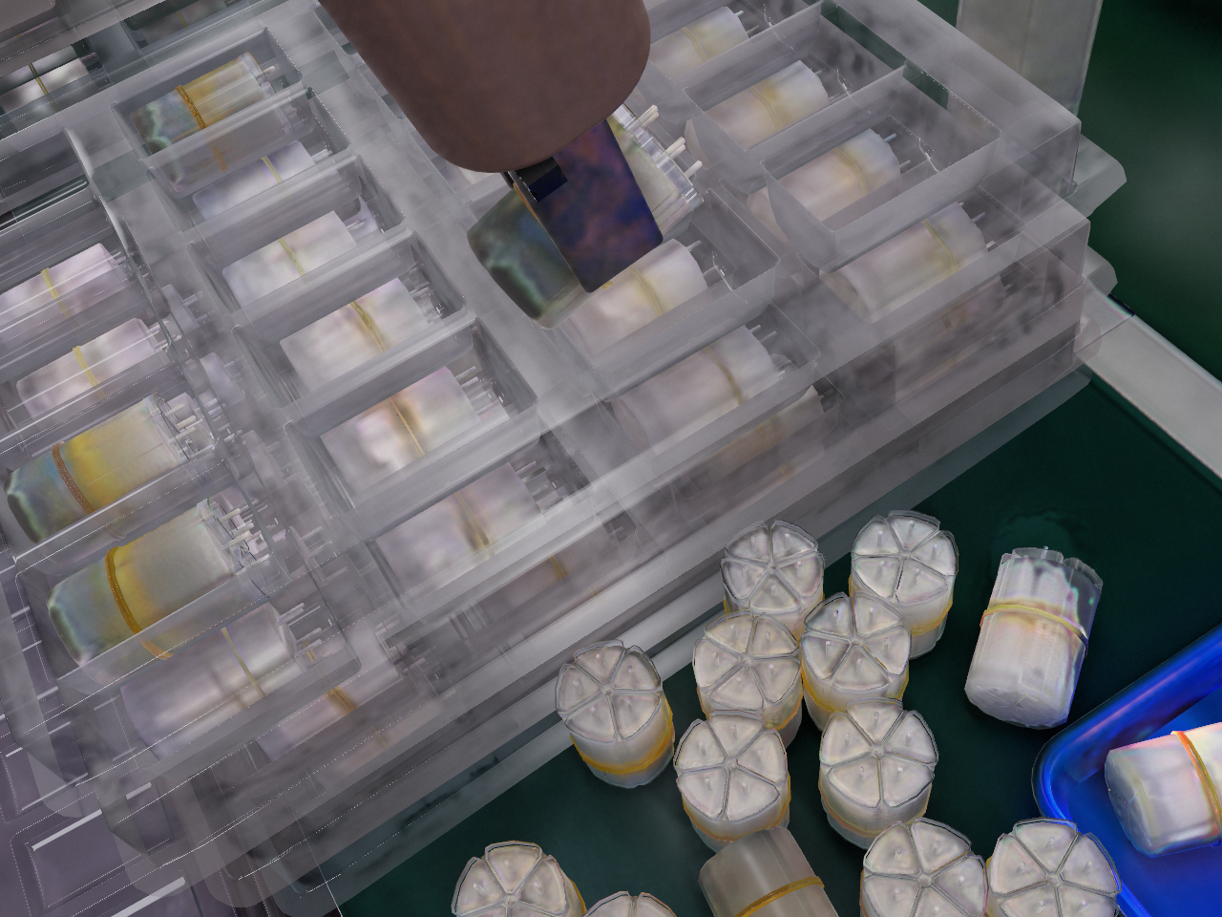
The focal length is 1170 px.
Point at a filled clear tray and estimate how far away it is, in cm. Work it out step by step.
Pixel: (196, 834)
Edges: (123, 861), (1113, 267)
Span in pixels = √((1113 − 123)² + (861 − 267)²) = 1155 px
True span ≈ 43.2 cm
Depth = focal length × true span ÷ span in pixels = 1170 × 43.2 ÷ 1155 = 43.8 cm
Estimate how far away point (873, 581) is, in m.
0.441
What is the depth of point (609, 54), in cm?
20.4
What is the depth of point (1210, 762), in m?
0.400
